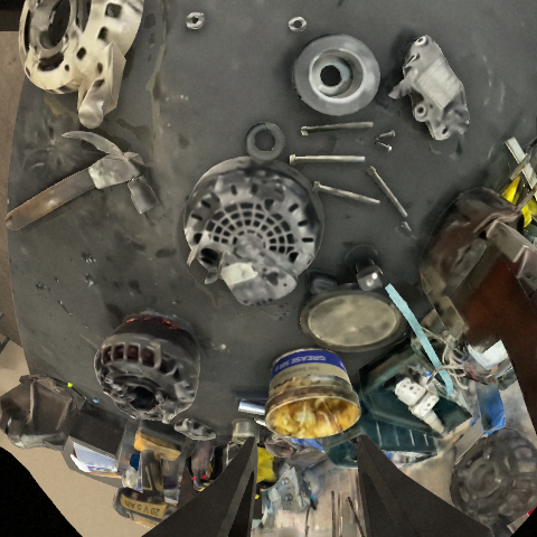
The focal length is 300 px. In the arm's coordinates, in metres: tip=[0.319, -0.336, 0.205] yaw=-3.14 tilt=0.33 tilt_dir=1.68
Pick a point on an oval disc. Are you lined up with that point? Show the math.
Oval disc: at (340, 329)
Where the gripper would land: (295, 245)
Error right in the image ~ 0.051 m
Error up in the image ~ -0.114 m
Image right, in the arm's axes = (cos(yaw), sin(yaw)) = (cos(-3.14), sin(-3.14)) = (-1.000, -0.002)
Image up, in the arm's axes = (-sin(yaw), cos(yaw)) = (0.002, -1.000)
Move = error right * image right + error up * image up = 0.051 * (-1.000, -0.002) + (-0.114) * (0.002, -1.000) = (-0.051, 0.114) m
Goal = tip + move = (0.319, -0.336) + (-0.051, 0.114) = (0.268, -0.222) m
Length of the move = sqrt((-0.051)**2 + 0.114**2) = 0.125 m
Lined up (within 0.02 m)? 0.125 >= 0.02, so no
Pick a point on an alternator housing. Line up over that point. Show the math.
Alternator housing: at (92, 62)
Where the gripper would land: (295, 245)
Error right in the image ~ -0.135 m
Error up in the image ~ 0.168 m
Image right, in the arm's axes = (cos(yaw), sin(yaw)) = (cos(-3.14), sin(-3.14)) = (-1.000, -0.002)
Image up, in the arm's axes = (-sin(yaw), cos(yaw)) = (0.002, -1.000)
Move = error right * image right + error up * image up = -0.135 * (-1.000, -0.002) + 0.168 * (0.002, -1.000) = (0.135, -0.168) m
Goal = tip + move = (0.319, -0.336) + (0.135, -0.168) = (0.454, -0.504) m
Length of the move = sqrt(0.135**2 + (-0.168)**2) = 0.216 m
Already lined up (within 0.02 m)? 0.216 >= 0.02, so no
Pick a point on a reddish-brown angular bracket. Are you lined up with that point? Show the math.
Reddish-brown angular bracket: at (520, 317)
Where the gripper would land: (295, 245)
Error right in the image ~ 0.155 m
Error up in the image ~ 0.008 m (as if seen from straight overhead; perspective puts the point's pixel below the landing spot)
Image right, in the arm's axes = (cos(yaw), sin(yaw)) = (cos(-3.14), sin(-3.14)) = (-1.000, -0.002)
Image up, in the arm's axes = (-sin(yaw), cos(yaw)) = (0.002, -1.000)
Move = error right * image right + error up * image up = 0.155 * (-1.000, -0.002) + 0.008 * (0.002, -1.000) = (-0.155, -0.008) m
Goal = tip + move = (0.319, -0.336) + (-0.155, -0.008) = (0.164, -0.344) m
Length of the move = sqrt((-0.155)**2 + (-0.008)**2) = 0.155 m
Lined up (within 0.02 m)? 0.155 >= 0.02, so no
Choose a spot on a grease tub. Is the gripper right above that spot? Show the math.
Grease tub: at (291, 401)
Where the gripper would land: (295, 245)
Error right in the image ~ -0.006 m
Error up in the image ~ -0.163 m
Image right, in the arm's axes = (cos(yaw), sin(yaw)) = (cos(-3.14), sin(-3.14)) = (-1.000, -0.002)
Image up, in the arm's axes = (-sin(yaw), cos(yaw)) = (0.002, -1.000)
Move = error right * image right + error up * image up = -0.006 * (-1.000, -0.002) + (-0.163) * (0.002, -1.000) = (0.006, 0.163) m
Goal = tip + move = (0.319, -0.336) + (0.006, 0.163) = (0.325, -0.173) m
Length of the move = sqrt(0.006**2 + 0.163**2) = 0.163 m
Lined up (within 0.02 m)? 0.163 >= 0.02, so no
